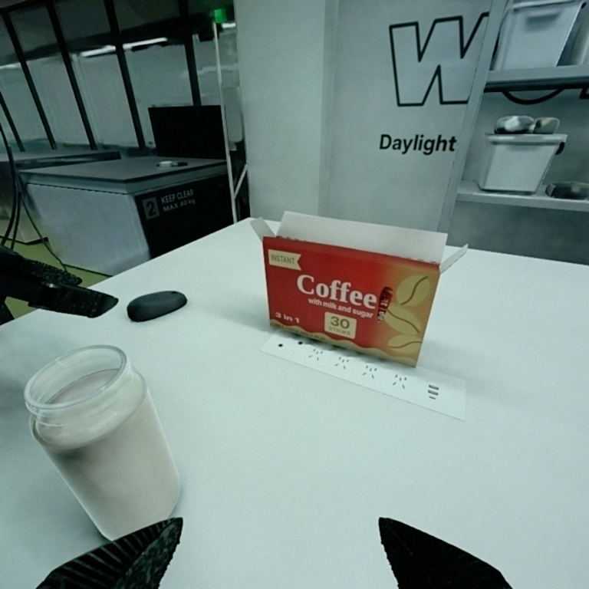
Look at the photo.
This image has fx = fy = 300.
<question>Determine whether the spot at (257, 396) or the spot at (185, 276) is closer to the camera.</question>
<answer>The spot at (257, 396)</answer>
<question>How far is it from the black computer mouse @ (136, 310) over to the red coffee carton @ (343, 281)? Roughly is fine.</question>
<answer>Approximately 37 centimeters</answer>
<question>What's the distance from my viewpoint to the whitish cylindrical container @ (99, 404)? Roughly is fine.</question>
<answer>Approximately 19 centimeters</answer>
